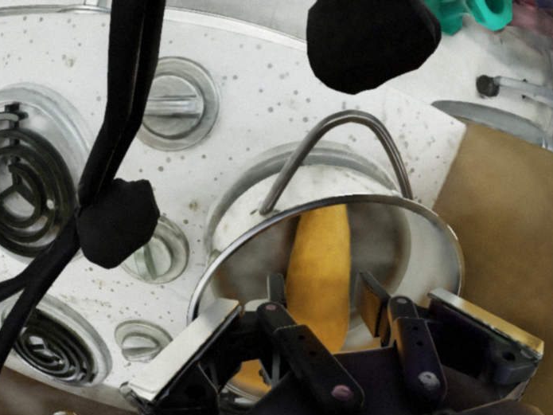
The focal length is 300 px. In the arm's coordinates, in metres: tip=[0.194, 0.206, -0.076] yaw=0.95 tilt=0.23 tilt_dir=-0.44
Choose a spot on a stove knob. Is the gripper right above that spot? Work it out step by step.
Stove knob: at (149, 350)
Spot straight below the gripper: (314, 273)
Gap right in the image ≈ -0.122 m
Gap up in the image ≈ -0.081 m
Image right, in the arm's axes = (cos(yaw), sin(yaw)) = (cos(0.95), sin(0.95)) = (0.582, 0.813)
Image up, in the arm's axes = (-sin(yaw), cos(yaw)) = (-0.813, 0.582)
Move = gap right × image right + gap up × image up = -0.122 × (0.582, 0.813) + (-0.081) × (-0.813, 0.582) = (-0.005, -0.146) m
New position = tip + move = (0.194, 0.206) + (-0.005, -0.146) = (0.189, 0.060) m
Length of the move = √((-0.005)² + (-0.146)²) = 0.146 m
Lined up (within 0.02 m)? 0.146 ≥ 0.02, so no
